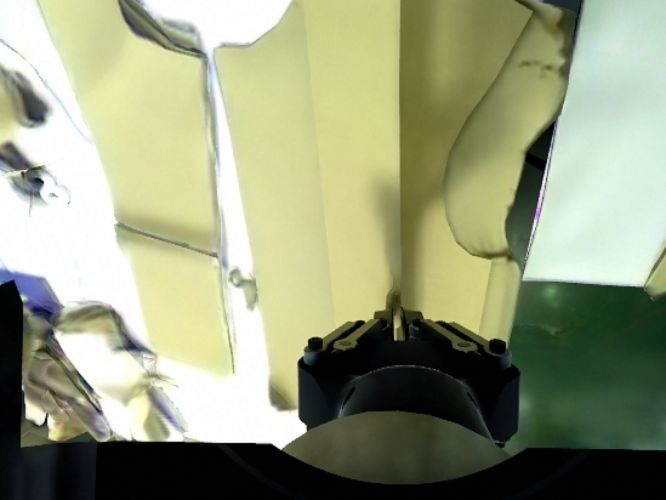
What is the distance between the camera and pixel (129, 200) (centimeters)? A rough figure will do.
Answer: 47
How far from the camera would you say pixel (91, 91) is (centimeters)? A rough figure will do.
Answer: 40
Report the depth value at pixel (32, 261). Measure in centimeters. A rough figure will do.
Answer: 69
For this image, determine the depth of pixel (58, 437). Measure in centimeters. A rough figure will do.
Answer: 87
